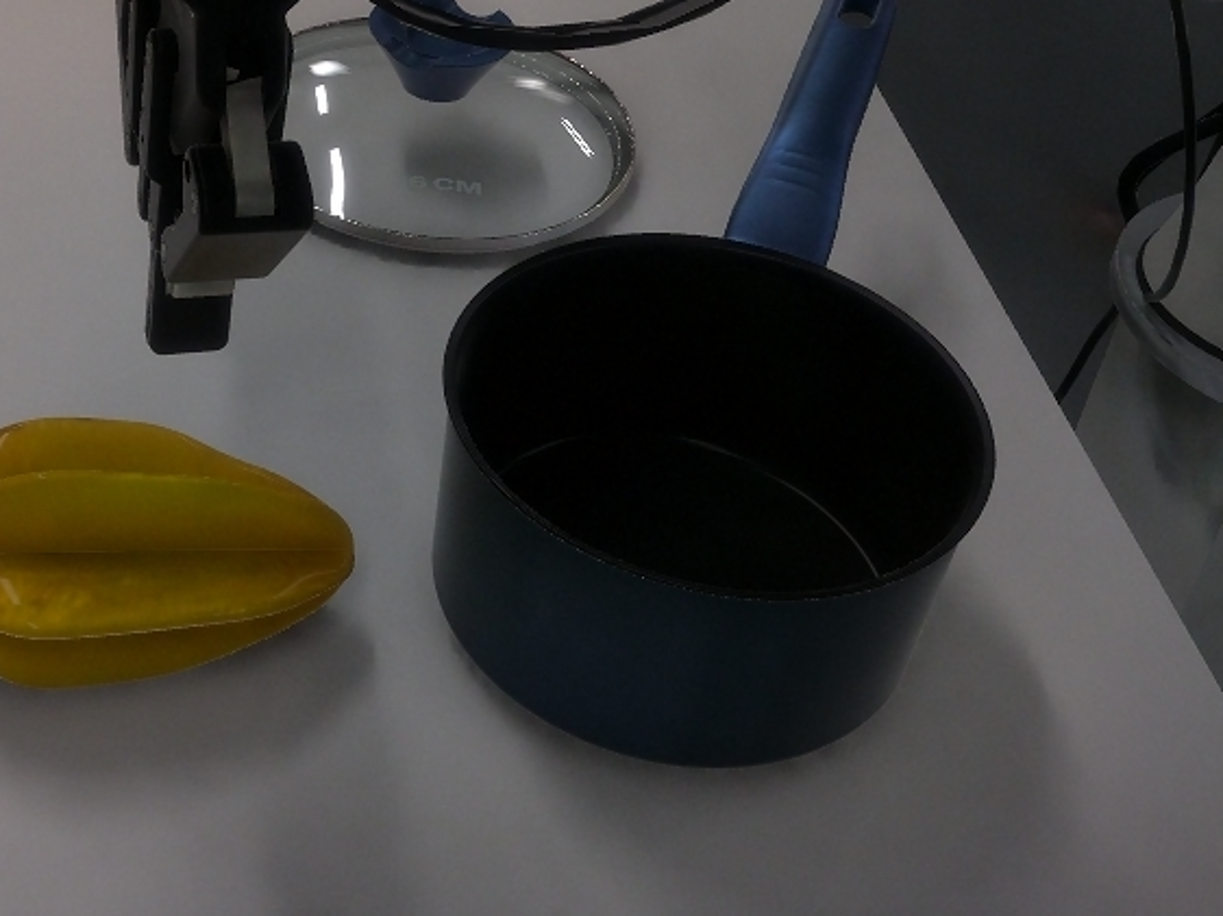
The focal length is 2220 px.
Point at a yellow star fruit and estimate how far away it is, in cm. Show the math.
Pixel: (46, 564)
Endpoints: (7, 426), (223, 656)
Apparent span = √((223 − 7)² + (656 − 426)²) = 316 px
True span ≈ 9.8 cm
Depth = focal length × true span ÷ apparent span = 2220 × 9.8 ÷ 316 = 68.8 cm
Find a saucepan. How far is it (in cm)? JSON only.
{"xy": [738, 599], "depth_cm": 62.8}
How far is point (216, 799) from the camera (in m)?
0.66
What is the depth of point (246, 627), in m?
0.69
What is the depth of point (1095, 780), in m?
0.70
